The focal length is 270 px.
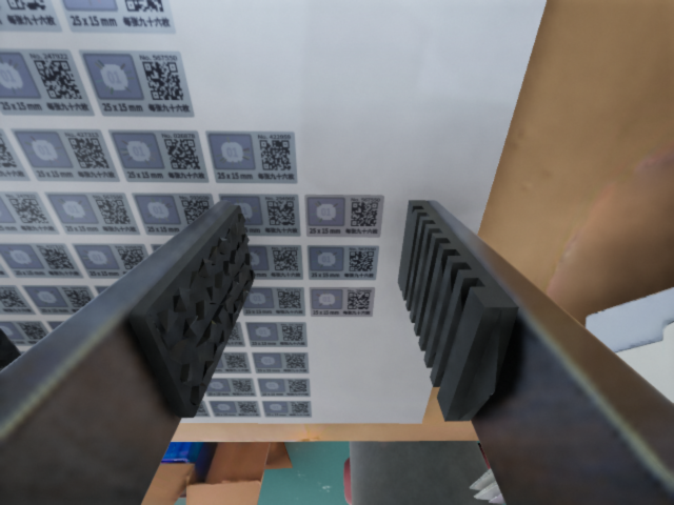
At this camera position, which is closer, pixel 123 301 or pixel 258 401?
pixel 123 301

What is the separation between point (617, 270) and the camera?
106 mm

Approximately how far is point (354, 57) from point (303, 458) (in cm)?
203.2

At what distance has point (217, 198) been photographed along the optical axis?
0.086 metres

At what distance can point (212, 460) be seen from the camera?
127.0 cm

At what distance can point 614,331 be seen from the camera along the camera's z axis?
0.085m

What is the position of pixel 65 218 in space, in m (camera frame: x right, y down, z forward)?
(-0.089, -0.011, 0.090)

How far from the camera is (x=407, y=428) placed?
0.161 m

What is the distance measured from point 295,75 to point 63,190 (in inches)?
3.16

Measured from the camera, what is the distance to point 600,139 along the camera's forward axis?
0.082 m

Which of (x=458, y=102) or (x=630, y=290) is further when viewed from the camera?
(x=630, y=290)

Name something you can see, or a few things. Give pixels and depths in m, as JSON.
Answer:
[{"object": "small rectangular sticker", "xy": [331, 219], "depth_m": 0.090}]

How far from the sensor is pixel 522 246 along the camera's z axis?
10.0 centimetres

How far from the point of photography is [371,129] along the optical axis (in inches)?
3.02

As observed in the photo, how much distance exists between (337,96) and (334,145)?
0.49 inches

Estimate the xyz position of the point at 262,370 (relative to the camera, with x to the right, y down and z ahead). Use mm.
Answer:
(-35, 55, 128)

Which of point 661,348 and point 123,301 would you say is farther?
point 661,348

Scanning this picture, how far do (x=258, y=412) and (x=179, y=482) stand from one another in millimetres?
1764
